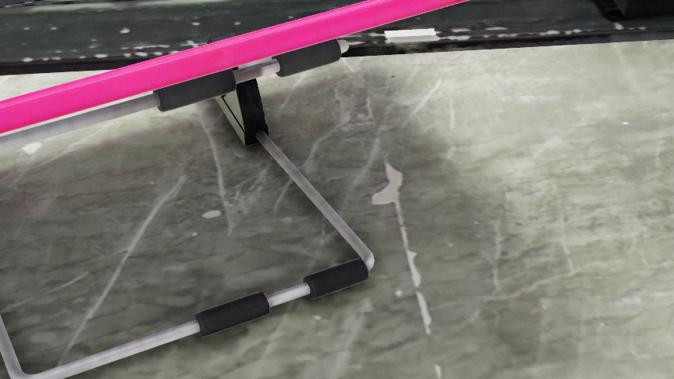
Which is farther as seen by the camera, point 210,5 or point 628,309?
point 210,5

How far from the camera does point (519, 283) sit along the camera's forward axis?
0.44m

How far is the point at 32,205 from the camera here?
47.6 centimetres

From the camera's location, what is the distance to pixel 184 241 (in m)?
0.46

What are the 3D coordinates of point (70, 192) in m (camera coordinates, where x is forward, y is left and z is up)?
(0.484, 0.125, -0.001)

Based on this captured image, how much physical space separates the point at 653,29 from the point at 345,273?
283 millimetres

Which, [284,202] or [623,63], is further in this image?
[623,63]

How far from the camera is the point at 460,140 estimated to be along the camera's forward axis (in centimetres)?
52.1

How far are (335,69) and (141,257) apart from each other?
7.06 inches

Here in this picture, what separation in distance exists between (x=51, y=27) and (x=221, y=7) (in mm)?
101

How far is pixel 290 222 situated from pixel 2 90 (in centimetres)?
19.3

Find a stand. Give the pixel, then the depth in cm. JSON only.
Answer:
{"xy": [245, 109], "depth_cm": 50.6}

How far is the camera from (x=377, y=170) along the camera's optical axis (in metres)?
0.50

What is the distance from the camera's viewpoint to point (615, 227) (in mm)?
469

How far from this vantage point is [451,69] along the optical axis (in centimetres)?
57.6

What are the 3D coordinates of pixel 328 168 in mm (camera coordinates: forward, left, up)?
(502, 4, 10)

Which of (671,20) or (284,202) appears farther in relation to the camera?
(671,20)

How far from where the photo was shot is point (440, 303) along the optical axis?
0.43 m
